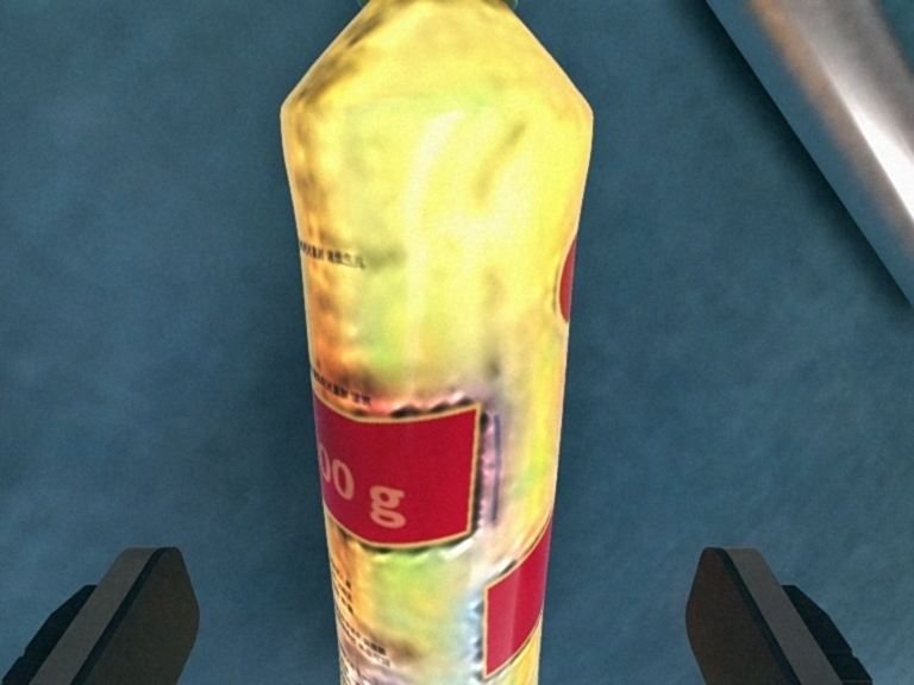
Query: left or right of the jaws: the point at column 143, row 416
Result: I'm going with left.
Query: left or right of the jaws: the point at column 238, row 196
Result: I'm going with left.
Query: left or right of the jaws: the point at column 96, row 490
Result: I'm going with left.
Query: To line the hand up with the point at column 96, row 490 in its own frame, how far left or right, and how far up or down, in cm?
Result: Shift 10.0 cm left and 3.0 cm down.
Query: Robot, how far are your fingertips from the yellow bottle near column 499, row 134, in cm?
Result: I estimate 7.2 cm.
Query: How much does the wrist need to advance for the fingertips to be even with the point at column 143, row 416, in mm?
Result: Estimated 55 mm.
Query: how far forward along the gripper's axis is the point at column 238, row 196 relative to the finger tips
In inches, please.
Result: Approximately 2.7 in.
